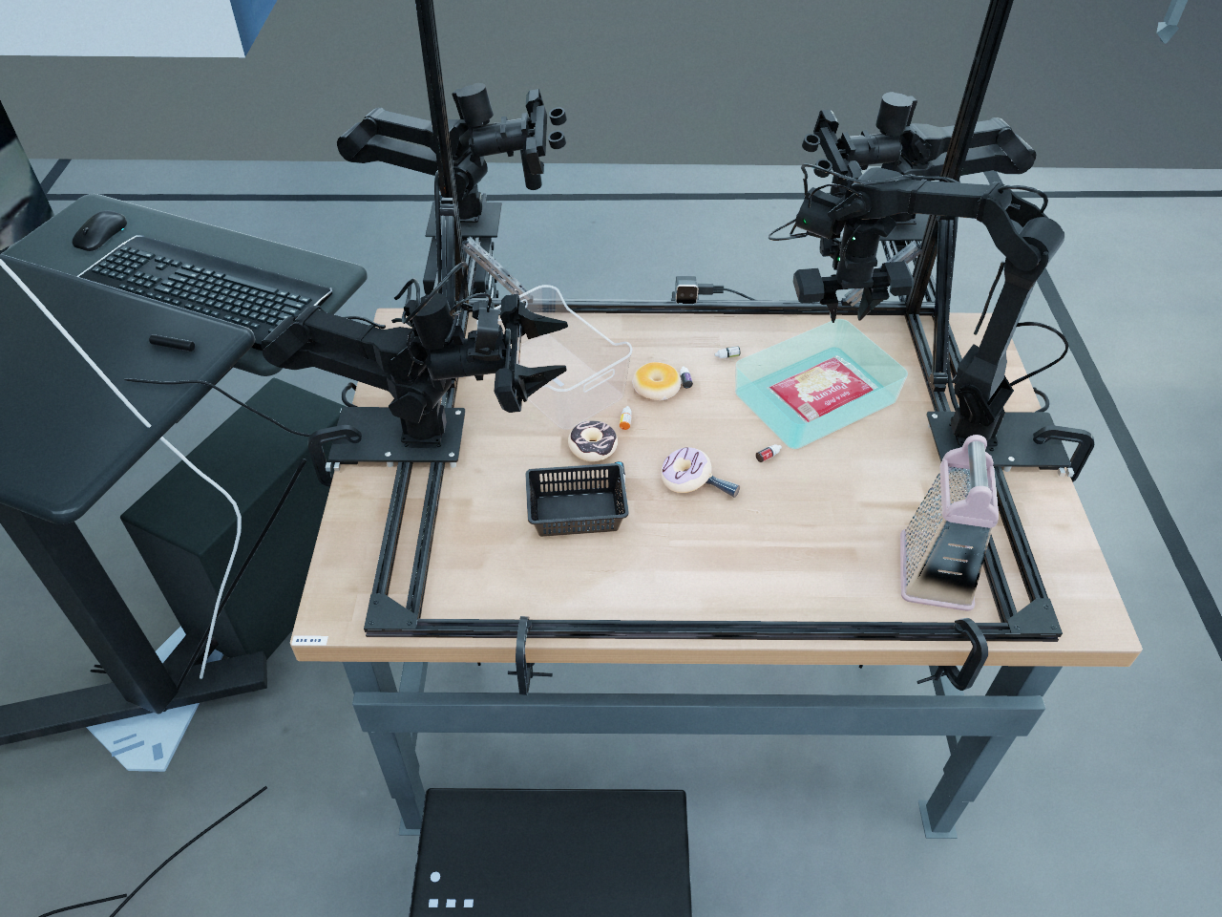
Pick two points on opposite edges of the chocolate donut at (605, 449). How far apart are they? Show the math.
True size: about 8.2 cm
Edge pixels: (568, 440), (617, 440)
Size in the image = 617 - 568 = 49 px
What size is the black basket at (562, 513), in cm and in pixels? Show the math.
True size: about 15.3 cm
Edge pixels: (527, 503), (626, 496)
Size in the image = sqrt((626 - 527)^2 + (503 - 496)^2) = 99 px
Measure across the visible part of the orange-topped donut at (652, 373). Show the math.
True size: about 8.6 cm
Edge pixels: (632, 381), (680, 381)
Size in the image = 680 - 632 = 48 px
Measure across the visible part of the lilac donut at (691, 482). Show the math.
True size: about 8.2 cm
Edge pixels: (663, 481), (709, 458)
Size in the image = sqrt((709 - 663)^2 + (481 - 458)^2) = 51 px
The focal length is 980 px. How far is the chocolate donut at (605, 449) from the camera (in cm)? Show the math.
Depth = focal length * true size / size in the image = 980 * 8.2 / 49 = 164.0 cm
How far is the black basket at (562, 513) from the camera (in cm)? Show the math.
Depth = focal length * true size / size in the image = 980 * 15.3 / 99 = 151.5 cm
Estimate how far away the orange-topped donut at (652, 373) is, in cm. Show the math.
Depth = focal length * true size / size in the image = 980 * 8.6 / 48 = 175.6 cm
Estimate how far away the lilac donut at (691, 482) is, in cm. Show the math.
Depth = focal length * true size / size in the image = 980 * 8.2 / 51 = 157.6 cm
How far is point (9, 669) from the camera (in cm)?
236.9
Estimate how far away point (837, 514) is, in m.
1.570
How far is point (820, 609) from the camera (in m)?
1.446
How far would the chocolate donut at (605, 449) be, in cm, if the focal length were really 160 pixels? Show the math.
Depth = focal length * true size / size in the image = 160 * 8.2 / 49 = 26.8 cm
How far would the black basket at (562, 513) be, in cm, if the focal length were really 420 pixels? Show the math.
Depth = focal length * true size / size in the image = 420 * 15.3 / 99 = 64.9 cm
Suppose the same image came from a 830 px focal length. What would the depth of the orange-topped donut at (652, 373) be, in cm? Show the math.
Depth = focal length * true size / size in the image = 830 * 8.6 / 48 = 148.7 cm
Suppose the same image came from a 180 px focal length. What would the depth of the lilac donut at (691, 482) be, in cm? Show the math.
Depth = focal length * true size / size in the image = 180 * 8.2 / 51 = 28.9 cm
